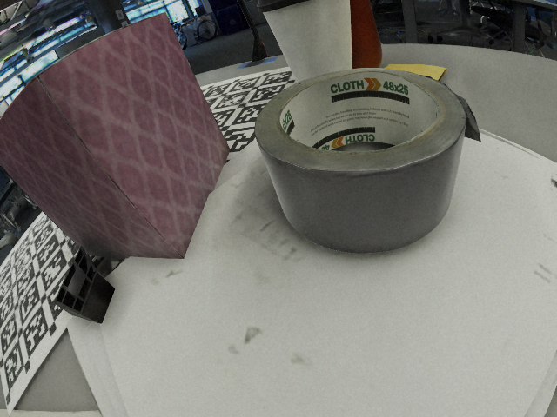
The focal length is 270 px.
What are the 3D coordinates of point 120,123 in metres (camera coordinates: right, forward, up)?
(-0.076, 0.111, 0.041)

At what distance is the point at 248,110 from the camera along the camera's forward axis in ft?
0.903

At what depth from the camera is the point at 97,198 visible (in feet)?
0.390

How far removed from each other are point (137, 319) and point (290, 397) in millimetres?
96

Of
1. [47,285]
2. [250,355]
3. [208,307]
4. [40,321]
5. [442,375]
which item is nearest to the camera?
[442,375]

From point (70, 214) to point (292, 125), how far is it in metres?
0.153

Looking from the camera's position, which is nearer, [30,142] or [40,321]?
[30,142]

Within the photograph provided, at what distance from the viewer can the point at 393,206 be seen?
0.094 m

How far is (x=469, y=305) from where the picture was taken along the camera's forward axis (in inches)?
3.50

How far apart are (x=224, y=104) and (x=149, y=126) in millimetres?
197

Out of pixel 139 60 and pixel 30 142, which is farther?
pixel 139 60

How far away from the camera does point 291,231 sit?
14.5 cm

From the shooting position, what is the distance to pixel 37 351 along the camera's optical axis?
0.133m

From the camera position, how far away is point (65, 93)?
79 mm

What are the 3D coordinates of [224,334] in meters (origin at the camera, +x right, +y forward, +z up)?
(-0.025, 0.113, -0.058)

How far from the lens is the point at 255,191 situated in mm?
176

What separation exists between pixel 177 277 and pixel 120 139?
0.082 m
